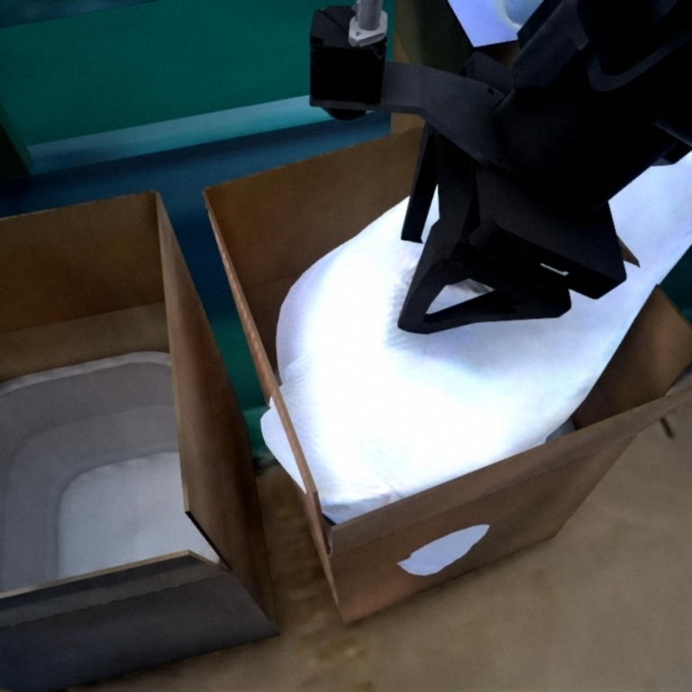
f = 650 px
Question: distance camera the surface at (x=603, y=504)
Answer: 521 millimeters

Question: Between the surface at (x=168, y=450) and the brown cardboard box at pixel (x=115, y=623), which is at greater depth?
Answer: The surface at (x=168, y=450)

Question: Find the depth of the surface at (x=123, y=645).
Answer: 393 millimeters

